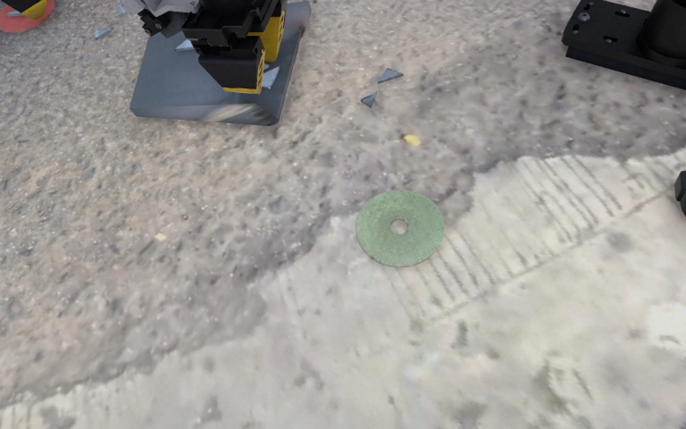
required jaw opening for the green cutting disc @ (422, 211): 8.0 cm.
the green cutting disc @ (422, 211) camera distance: 46.0 cm.
